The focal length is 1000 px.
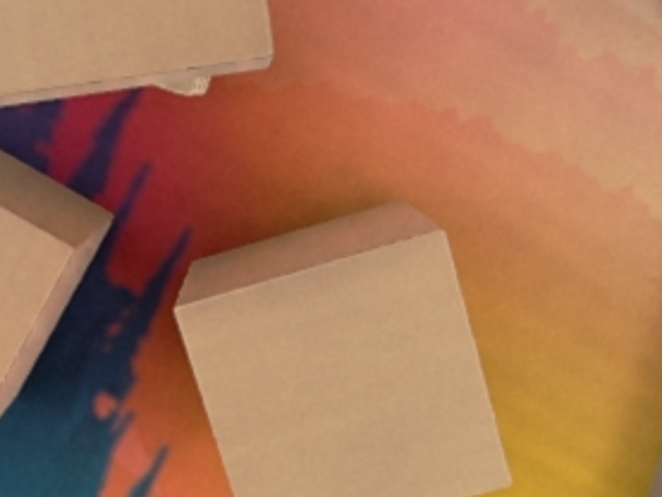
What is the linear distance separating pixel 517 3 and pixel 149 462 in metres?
0.158

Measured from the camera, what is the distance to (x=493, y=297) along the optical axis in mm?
277

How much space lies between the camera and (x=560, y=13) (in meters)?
0.267

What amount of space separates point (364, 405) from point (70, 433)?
0.100 m

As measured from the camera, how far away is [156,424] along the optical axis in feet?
0.905

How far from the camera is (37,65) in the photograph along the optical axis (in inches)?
5.82

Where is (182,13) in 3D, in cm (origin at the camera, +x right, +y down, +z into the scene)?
(-2.2, -3.5, 14.8)

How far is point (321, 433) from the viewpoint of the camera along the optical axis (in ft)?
0.715

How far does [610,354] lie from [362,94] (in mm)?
99

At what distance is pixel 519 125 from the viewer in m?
0.271

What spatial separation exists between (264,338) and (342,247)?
0.028 metres

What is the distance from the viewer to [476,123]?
0.885 feet

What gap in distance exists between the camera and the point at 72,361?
27.2 cm

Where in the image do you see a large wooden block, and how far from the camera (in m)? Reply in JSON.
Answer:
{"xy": [314, 393], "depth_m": 0.216}

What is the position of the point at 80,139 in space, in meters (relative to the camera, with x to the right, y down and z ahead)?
(-0.067, -0.029, 0.263)
